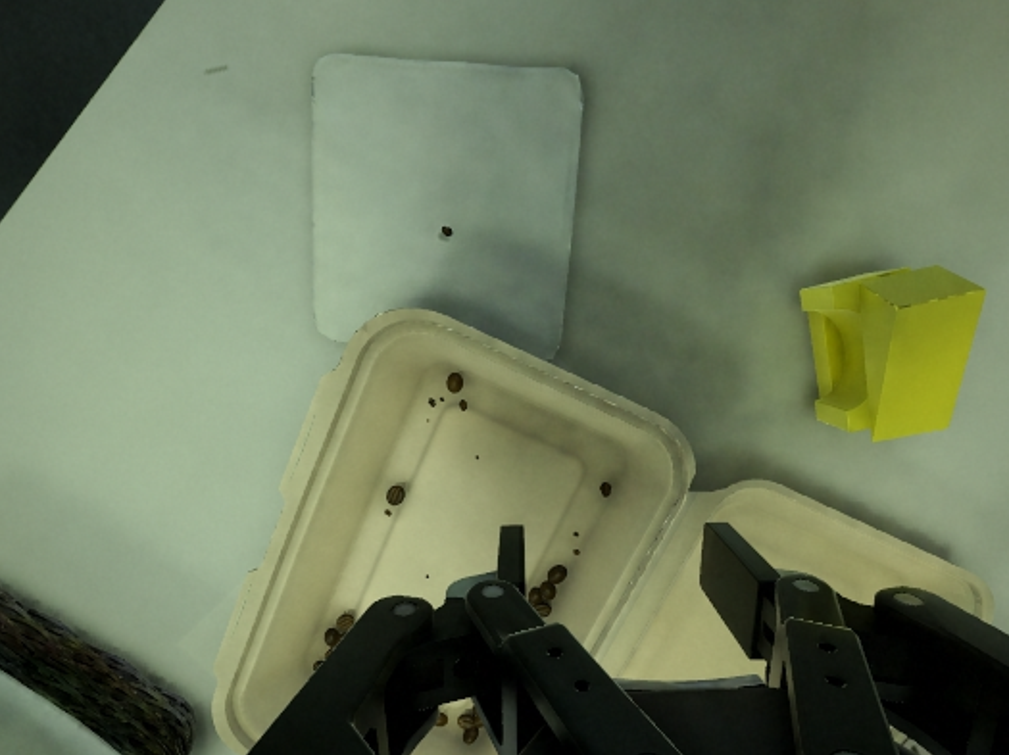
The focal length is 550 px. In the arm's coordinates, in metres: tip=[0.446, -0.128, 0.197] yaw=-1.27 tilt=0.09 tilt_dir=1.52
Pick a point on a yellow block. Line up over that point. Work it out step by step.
Yellow block: at (935, 346)
Going straight down, the gripper lands at: (589, 461)
Gap right in the picture ≈ 0.120 m
Gap up in the picture ≈ 0.059 m
Picture right, in the arm's axes = (cos(yaw), sin(yaw)) = (cos(-1.27), sin(-1.27)) = (0.296, -0.955)
Picture up, in the arm's axes = (-sin(yaw), cos(yaw)) = (0.955, 0.296)
Move = gap right · picture right + gap up · picture up = 0.120 · (0.296, -0.955) + 0.059 · (0.955, 0.296) = (0.092, -0.097) m
New position = tip + move = (0.446, -0.128) + (0.092, -0.097) = (0.538, -0.225) m
Length of the move = √(0.092² + (-0.097)²) = 0.134 m
Lined up already (within 0.02 m)? 0.134 ≥ 0.02, so no
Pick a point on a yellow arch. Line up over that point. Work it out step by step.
Yellow arch: at (850, 396)
Going straight down, the gripper lands at: (589, 461)
Gap right in the picture ≈ 0.107 m
Gap up in the picture ≈ 0.037 m
Picture right, in the arm's axes = (cos(yaw), sin(yaw)) = (cos(-1.27), sin(-1.27)) = (0.296, -0.955)
Picture up, in the arm's axes = (-sin(yaw), cos(yaw)) = (0.955, 0.296)
Move = gap right · picture right + gap up · picture up = 0.107 · (0.296, -0.955) + 0.037 · (0.955, 0.296) = (0.067, -0.091) m
New position = tip + move = (0.446, -0.128) + (0.067, -0.091) = (0.513, -0.219) m
Length of the move = √(0.067² + (-0.091)²) = 0.113 m
Lined up already (within 0.02 m)? 0.113 ≥ 0.02, so no
